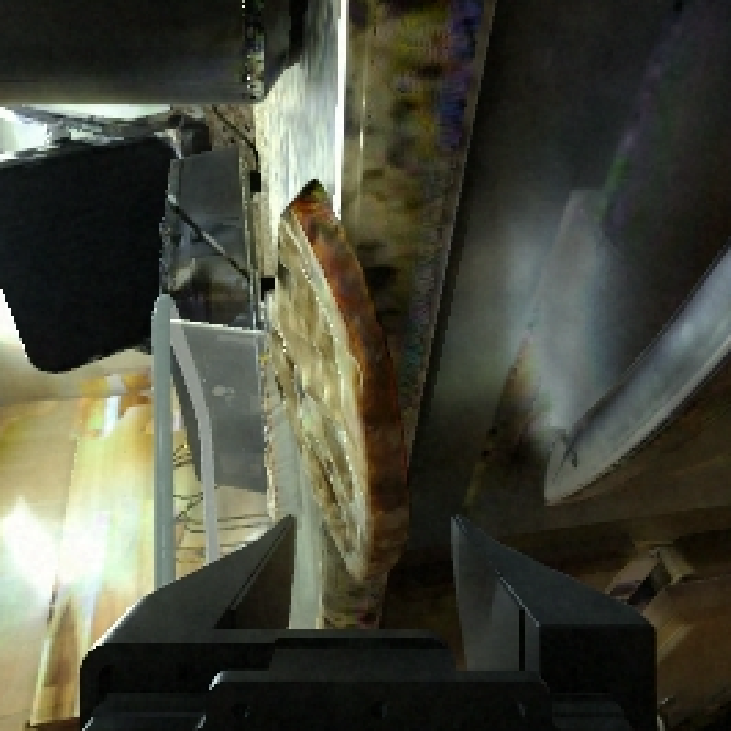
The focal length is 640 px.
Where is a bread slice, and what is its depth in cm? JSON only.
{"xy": [331, 372], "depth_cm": 16.6}
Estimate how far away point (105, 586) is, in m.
0.831
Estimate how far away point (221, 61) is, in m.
0.157
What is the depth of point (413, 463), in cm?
26.8
